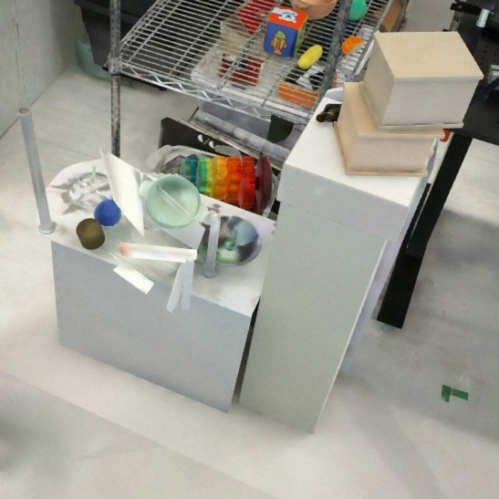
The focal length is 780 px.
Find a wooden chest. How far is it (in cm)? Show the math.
Pixel: (401, 89)
Opposite edges: (359, 82), (482, 78)
Size in the image = √((482 − 359)² + (82 − 78)²) = 123 px
Actual size ≈ 22.1 cm
Distance = focal length × actual size / size in the image = 780 × 22.1 / 123 = 140.1 cm
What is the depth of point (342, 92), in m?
1.56
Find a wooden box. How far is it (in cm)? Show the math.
Pixel: (392, 149)
Opposite edges: (336, 121), (425, 162)
Size in the image = √((425 − 336)² + (162 − 121)²) = 98 px
Actual size ≈ 18.8 cm
Distance = focal length × actual size / size in the image = 780 × 18.8 / 98 = 149.6 cm
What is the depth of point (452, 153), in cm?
204.0
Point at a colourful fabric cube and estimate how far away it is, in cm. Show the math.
Pixel: (283, 34)
Opposite edges: (280, 56), (289, 7)
Size in the image = √((289 − 280)² + (56 − 7)²) = 50 px
Actual size ≈ 12.1 cm
Distance = focal length × actual size / size in the image = 780 × 12.1 / 50 = 188.8 cm
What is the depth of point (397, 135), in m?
1.36
